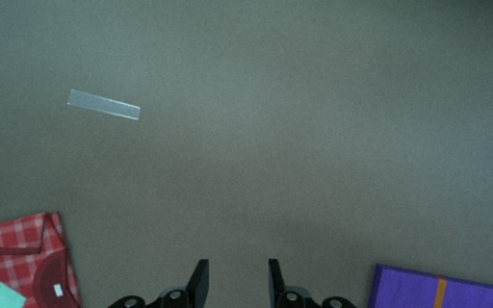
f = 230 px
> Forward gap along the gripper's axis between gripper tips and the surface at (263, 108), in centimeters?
28.0 cm
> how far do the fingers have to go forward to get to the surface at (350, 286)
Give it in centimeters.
29.3 cm
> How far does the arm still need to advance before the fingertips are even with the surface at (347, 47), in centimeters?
28.2 cm
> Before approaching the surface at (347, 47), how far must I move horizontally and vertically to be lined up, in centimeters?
18.9 cm right; 28.1 cm up
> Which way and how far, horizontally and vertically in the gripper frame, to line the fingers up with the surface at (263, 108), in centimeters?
3.1 cm right; 16.6 cm up
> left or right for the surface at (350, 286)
right
